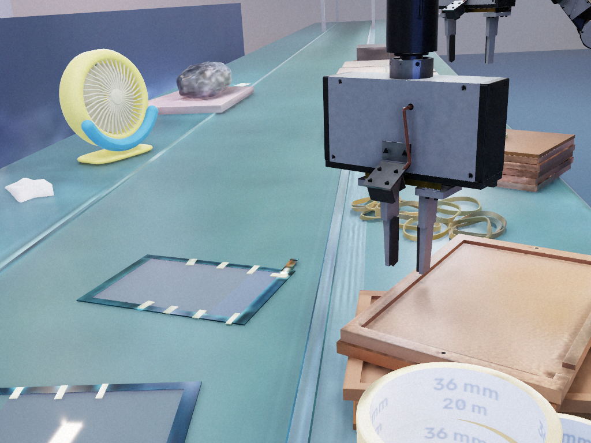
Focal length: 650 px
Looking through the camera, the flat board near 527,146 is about 106 centimetres away.
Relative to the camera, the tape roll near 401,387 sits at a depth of 31 centimetres.
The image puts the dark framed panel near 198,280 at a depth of 78 centimetres.
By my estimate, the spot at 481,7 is 107 centimetres from the camera.
